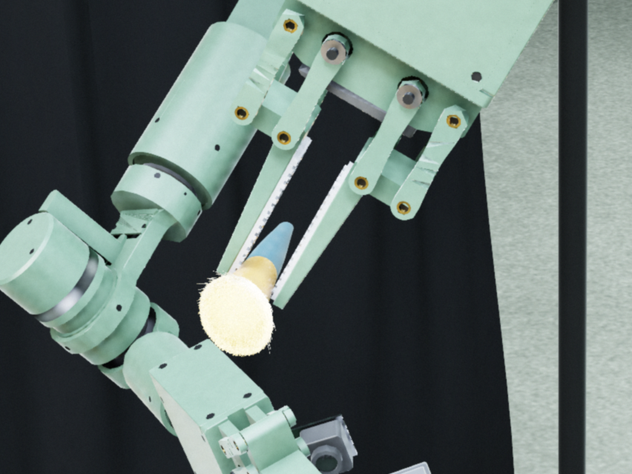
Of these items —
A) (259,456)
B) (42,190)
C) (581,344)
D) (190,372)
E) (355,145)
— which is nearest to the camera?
(259,456)

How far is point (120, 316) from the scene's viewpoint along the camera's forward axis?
4.150ft

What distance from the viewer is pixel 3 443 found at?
2083 mm

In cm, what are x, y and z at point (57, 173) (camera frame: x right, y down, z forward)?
(-25.4, -6.2, 201.1)

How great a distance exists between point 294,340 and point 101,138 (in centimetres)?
36.3

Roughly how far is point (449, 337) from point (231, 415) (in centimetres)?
136.1

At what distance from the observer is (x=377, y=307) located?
7.636 ft

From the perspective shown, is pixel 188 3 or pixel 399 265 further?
pixel 399 265

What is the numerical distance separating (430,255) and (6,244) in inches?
45.92

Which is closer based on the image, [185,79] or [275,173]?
[275,173]

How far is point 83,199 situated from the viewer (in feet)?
6.635

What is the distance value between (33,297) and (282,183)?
1.406 feet

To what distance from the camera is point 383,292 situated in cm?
233.3

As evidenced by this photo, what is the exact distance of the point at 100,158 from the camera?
6.792 ft

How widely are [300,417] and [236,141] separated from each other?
40.94 inches

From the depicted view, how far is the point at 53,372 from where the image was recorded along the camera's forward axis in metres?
2.103

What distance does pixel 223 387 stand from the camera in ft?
3.688

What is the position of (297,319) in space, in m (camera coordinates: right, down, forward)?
(-0.021, 0.092, 2.283)

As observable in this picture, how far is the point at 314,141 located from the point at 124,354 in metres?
0.949

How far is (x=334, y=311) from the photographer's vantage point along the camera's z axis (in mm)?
2303

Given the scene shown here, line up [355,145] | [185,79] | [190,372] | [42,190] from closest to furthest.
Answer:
[190,372], [185,79], [42,190], [355,145]

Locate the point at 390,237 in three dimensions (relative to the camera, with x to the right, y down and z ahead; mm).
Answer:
(84, 1, 2320)
